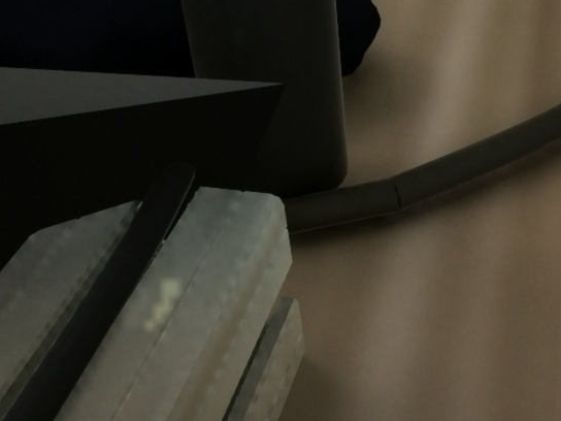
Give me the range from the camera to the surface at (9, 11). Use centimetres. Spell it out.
Twenty-two centimetres.
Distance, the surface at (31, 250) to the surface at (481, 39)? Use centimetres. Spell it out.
Sixteen centimetres.
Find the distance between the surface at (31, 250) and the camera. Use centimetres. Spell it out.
Thirteen centimetres.
